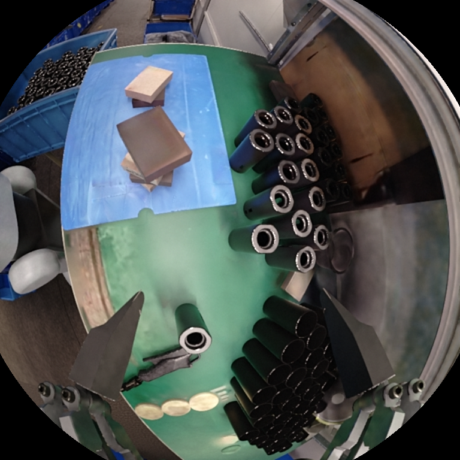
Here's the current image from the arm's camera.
**What is the Euclidean distance from the gripper fingertips to the black hollow cylinder at (273, 309)? Answer in centimeters.**
about 28.0cm

**Estimate how far the black air blow gun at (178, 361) sits to the left or right of the gripper tips. Answer in centimeters.**
left: 10.2cm

**The sanding sponge at (138, 88): left or right of the hand?**
left

**If I want the fingers aimed exactly at pixel (276, 306), how do I shift them without going forward? Answer in centimeters.**
right: 9.1cm, down: 21.9cm

**In the tool frame, what's the up-or-down component of the offset to the black air blow gun from the tool axis? Answer in centimeters.**
down: 28.9cm

**Which side would I find pixel (62, 212) on relative to my fingers, left or right?**
left

